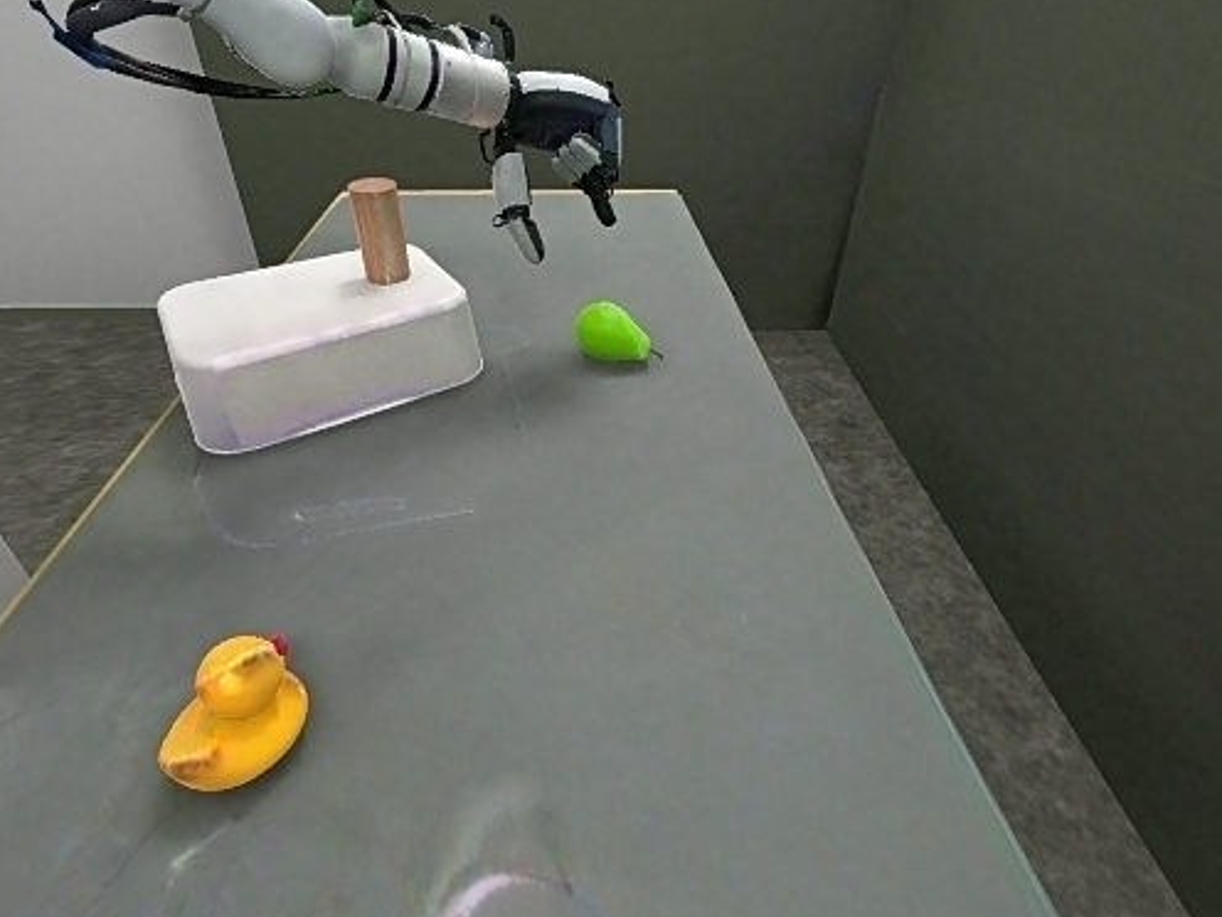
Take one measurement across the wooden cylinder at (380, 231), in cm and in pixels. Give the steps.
Real size ≈ 10.6 cm
Opposite edges: (370, 177), (391, 284)
Apparent size = √((391 − 370)² + (284 − 177)²) = 109 px
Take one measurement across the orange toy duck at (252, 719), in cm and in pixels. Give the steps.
Real size ≈ 5.9 cm
Opposite edges: (197, 693), (295, 740)
Apparent size = √((295 − 197)² + (740 − 693)²) = 109 px
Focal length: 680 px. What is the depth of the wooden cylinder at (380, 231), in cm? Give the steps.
Depth = focal length × real size / apparent size = 680 × 10.6 / 109 = 66.1 cm
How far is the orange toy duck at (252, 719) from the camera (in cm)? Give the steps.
Depth = focal length × real size / apparent size = 680 × 5.9 / 109 = 36.8 cm
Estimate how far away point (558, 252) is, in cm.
102.3
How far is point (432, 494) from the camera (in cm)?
57.6
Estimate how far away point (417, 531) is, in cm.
54.0
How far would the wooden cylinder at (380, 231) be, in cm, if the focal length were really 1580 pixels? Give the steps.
Depth = focal length × real size / apparent size = 1580 × 10.6 / 109 = 153.7 cm
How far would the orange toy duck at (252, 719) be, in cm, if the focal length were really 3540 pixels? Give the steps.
Depth = focal length × real size / apparent size = 3540 × 5.9 / 109 = 191.6 cm
